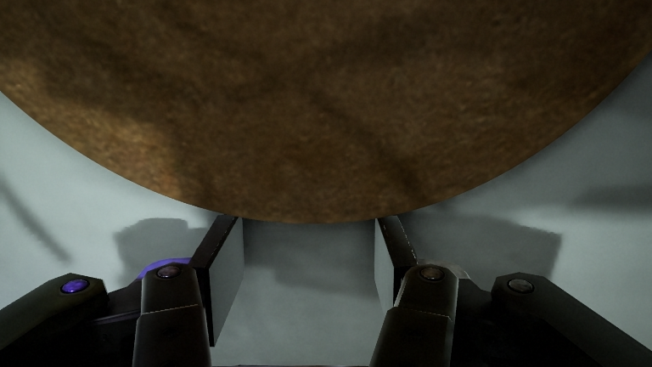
Query: how far is point <253, 350> off the gripper centerline, left or right? Round it.
Result: 0.02 metres left
Query: Estimate the straight-line distance from the gripper tips to point <328, 333>. Round it.
Result: 0.05 metres
Query: Is the separation between point <306, 330> and the tool tip below 0.03 metres?
Result: no
Query: how far is point <253, 350> off the gripper line vertically in the hand cam
Round it.
Result: 0.05 metres down
